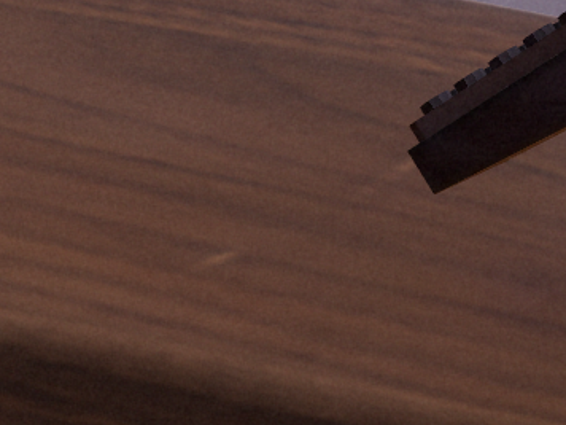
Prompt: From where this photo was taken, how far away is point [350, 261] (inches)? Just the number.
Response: 14.1

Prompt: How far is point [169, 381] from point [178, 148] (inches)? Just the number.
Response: 2.2

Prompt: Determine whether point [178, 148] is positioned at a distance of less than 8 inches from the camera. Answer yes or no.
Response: no

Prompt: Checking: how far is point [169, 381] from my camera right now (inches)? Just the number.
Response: 13.0

